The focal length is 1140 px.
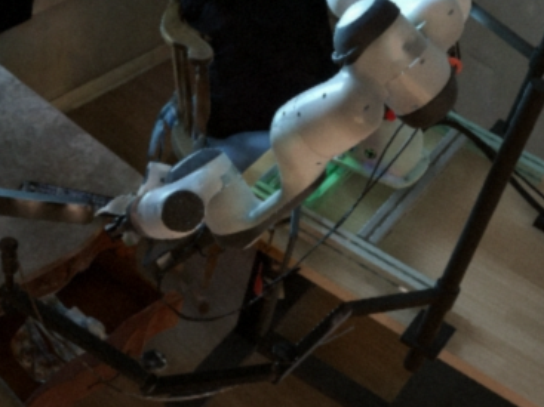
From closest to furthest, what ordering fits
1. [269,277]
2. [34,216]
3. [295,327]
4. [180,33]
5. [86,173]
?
[34,216], [269,277], [86,173], [180,33], [295,327]

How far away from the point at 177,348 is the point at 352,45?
128.8cm

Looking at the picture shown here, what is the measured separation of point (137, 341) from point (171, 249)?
0.376 m

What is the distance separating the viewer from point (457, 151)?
2.318 meters

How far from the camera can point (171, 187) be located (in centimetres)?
185.2

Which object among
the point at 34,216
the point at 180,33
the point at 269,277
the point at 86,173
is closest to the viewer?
the point at 34,216

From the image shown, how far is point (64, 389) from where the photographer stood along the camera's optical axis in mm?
2158

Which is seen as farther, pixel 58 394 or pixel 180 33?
pixel 180 33

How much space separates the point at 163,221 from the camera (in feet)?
5.993

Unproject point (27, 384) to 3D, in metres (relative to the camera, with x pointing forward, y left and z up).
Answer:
(2.219, 0.476, -0.352)

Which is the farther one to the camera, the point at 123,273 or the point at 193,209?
the point at 123,273

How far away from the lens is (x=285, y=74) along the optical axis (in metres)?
2.667

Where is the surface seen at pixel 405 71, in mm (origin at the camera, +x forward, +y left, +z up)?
(1676, -195, 193)

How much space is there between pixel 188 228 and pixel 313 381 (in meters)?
0.921

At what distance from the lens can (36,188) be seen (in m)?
2.242

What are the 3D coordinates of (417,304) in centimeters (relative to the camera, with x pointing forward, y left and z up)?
(185.7, -23.4, -16.3)

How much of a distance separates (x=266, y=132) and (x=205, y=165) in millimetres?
805

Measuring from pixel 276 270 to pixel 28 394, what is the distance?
54.6 cm

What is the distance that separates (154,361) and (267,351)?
1.158 metres

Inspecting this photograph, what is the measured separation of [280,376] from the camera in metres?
1.671

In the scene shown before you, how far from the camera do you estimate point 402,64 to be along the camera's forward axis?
167.4 cm

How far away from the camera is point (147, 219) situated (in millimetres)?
1875
